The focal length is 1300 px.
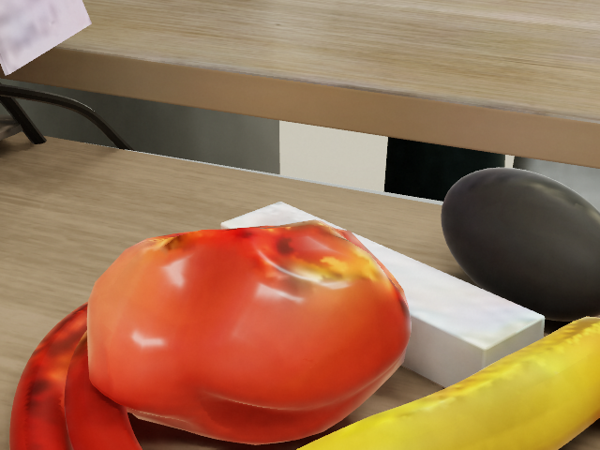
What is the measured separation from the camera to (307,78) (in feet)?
2.238

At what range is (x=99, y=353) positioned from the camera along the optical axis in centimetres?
41.9

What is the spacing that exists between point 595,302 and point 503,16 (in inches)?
13.79

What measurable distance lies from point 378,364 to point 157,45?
35.9cm

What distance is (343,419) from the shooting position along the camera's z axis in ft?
1.497

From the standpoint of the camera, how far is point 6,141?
715 mm

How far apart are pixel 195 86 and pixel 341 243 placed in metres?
0.296

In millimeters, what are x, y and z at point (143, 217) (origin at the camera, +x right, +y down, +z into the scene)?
(-75, -4, 620)

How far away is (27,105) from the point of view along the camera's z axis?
1.759 metres

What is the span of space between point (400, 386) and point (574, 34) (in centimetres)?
36.0

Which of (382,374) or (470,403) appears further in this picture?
(382,374)

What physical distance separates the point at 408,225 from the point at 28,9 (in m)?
0.200

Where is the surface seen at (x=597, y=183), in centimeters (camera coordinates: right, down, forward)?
(35.9, -5.0, 156.5)

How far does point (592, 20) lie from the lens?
79.8 centimetres

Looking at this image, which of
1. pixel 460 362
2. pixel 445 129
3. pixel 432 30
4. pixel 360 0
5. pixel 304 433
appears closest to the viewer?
pixel 304 433

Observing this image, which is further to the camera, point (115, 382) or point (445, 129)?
point (445, 129)

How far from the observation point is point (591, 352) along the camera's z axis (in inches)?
17.00

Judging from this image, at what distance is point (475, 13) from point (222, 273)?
442 millimetres

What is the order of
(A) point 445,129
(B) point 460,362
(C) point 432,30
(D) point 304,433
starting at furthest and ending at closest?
(C) point 432,30 → (A) point 445,129 → (B) point 460,362 → (D) point 304,433

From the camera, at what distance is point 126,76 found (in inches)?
28.47

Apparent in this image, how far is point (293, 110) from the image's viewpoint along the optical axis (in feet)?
2.257

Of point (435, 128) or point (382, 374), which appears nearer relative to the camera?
point (382, 374)

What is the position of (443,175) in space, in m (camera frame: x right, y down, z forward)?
(0.195, -0.067, 1.754)
